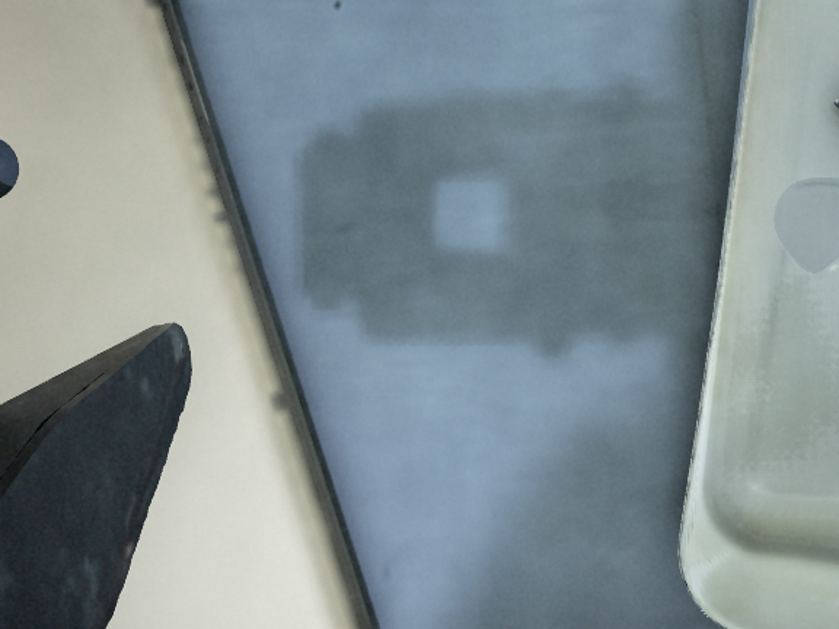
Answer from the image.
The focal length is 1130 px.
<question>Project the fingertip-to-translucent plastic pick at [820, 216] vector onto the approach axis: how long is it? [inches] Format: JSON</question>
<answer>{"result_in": 2.0}</answer>
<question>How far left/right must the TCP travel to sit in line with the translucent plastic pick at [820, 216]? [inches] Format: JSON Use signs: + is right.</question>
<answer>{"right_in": 1.6}</answer>
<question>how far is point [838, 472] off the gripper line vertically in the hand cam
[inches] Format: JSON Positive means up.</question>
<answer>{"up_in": -2.1}</answer>
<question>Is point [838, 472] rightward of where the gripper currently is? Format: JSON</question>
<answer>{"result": true}</answer>
